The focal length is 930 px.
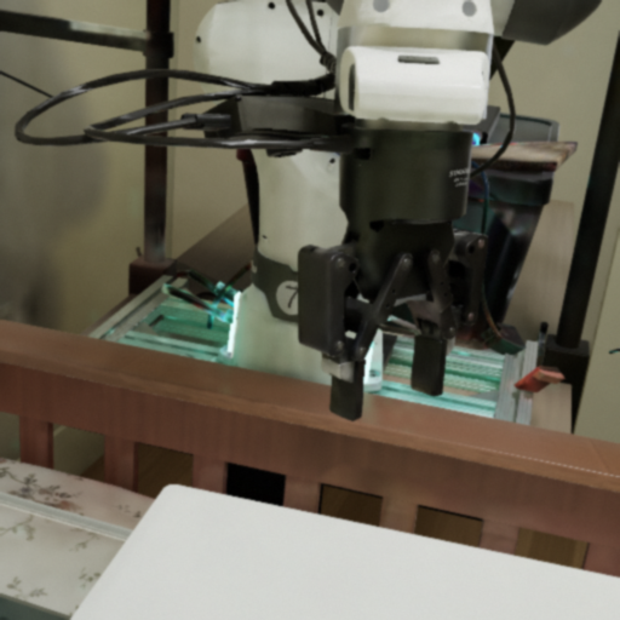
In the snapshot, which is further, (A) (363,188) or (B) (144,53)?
(B) (144,53)

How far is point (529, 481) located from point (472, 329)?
373 millimetres

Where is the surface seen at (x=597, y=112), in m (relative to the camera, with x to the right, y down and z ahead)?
(0.644, -0.443, 2.093)

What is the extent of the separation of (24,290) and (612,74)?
134.8 centimetres

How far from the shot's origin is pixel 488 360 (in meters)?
1.109

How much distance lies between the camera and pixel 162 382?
2.993 feet

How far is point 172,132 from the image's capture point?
2458 millimetres

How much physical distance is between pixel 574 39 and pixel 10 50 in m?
1.191

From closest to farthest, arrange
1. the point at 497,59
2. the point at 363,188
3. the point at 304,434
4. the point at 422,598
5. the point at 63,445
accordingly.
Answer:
the point at 422,598, the point at 363,188, the point at 497,59, the point at 304,434, the point at 63,445

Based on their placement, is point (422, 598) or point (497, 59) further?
point (497, 59)

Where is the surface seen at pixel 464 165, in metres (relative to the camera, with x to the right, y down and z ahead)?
(0.087, -0.081, 0.524)

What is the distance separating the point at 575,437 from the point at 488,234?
340mm

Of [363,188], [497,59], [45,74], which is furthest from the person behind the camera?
[45,74]

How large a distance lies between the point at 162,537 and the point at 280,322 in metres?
0.493

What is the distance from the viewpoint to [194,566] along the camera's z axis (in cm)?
45.0

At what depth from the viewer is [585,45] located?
2055 mm

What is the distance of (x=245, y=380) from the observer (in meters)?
0.929

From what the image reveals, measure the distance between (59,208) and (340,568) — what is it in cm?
171.7

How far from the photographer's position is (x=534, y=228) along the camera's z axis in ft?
3.751

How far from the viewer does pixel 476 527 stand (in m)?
2.288

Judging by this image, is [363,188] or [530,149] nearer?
[363,188]

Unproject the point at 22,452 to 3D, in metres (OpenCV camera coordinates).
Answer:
(-0.316, 0.156, 1.028)

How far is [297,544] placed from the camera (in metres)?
0.467
